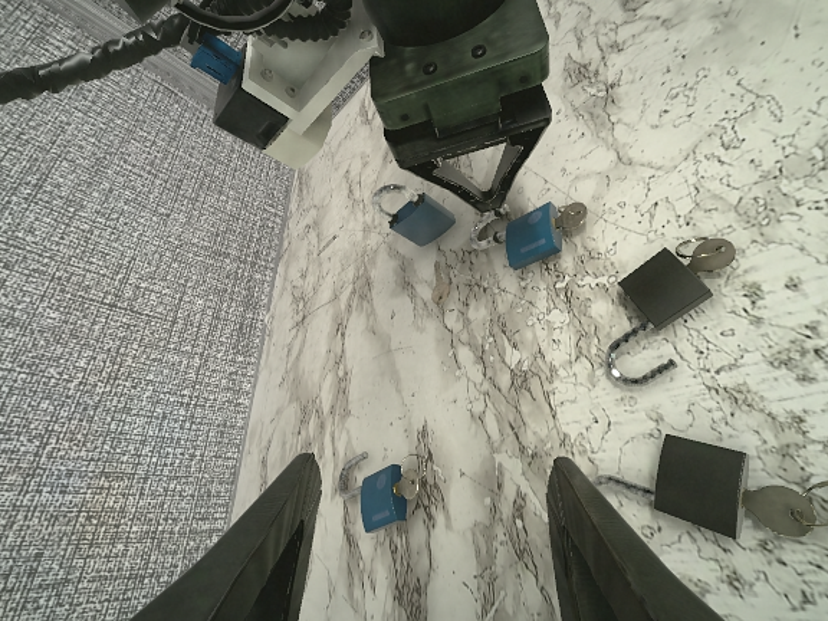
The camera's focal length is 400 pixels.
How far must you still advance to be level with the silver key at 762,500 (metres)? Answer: I'd say 0.030 metres.
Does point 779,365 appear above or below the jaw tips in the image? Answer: Point 779,365 appears above the jaw tips in the image.
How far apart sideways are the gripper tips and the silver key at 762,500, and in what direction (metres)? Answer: Just about 0.124 metres to the right.
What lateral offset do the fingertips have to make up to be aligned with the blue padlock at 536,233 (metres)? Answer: That's 0.067 metres to the right.
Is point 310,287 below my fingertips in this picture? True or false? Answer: False.
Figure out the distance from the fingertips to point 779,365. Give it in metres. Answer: Roughly 0.159 metres.
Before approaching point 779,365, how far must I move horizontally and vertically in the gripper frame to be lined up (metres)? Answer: Move 0.143 metres to the right and 0.018 metres down.
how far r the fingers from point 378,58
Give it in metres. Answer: Close to 0.153 metres.
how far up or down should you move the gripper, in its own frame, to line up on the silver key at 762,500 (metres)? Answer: Moving 0.051 metres down aligns it.
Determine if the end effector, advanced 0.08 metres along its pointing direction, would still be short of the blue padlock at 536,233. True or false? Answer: True
